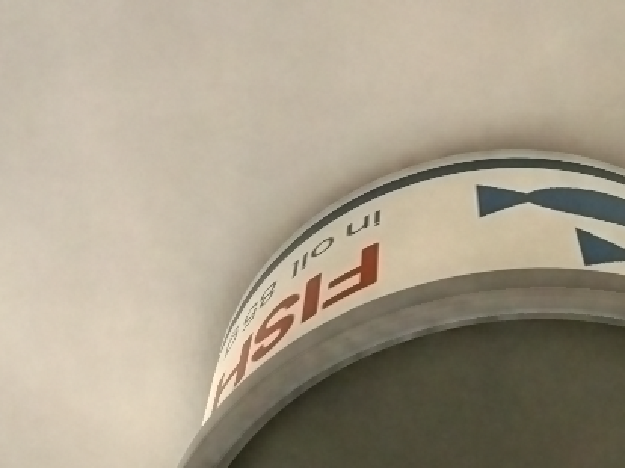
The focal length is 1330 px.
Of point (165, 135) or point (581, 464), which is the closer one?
point (581, 464)

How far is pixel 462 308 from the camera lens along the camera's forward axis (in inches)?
4.04

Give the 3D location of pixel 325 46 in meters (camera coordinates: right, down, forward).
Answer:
(0.001, -0.018, 0.128)

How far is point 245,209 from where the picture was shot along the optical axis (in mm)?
136

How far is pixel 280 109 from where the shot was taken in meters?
0.131

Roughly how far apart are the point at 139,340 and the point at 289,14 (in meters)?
0.040

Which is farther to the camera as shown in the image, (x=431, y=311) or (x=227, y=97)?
(x=227, y=97)

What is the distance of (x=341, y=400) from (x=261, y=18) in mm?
39

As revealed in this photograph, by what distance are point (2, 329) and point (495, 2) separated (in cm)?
6.3

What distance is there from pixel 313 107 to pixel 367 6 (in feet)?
0.038

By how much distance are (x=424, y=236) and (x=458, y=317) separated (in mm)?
16

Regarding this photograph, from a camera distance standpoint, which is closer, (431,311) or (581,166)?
(431,311)

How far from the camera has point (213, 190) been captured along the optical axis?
0.136 m

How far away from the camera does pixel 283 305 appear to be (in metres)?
0.123

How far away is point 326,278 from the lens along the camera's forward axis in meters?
0.120

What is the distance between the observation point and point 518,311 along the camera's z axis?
0.103 metres

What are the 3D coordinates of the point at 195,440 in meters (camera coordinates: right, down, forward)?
(-0.010, 0.017, 0.113)

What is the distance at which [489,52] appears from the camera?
12.7cm

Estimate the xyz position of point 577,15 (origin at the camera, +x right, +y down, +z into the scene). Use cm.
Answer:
(2.5, -2.1, 12.5)

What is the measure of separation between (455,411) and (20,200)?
53 mm

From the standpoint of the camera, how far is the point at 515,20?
12.6 centimetres
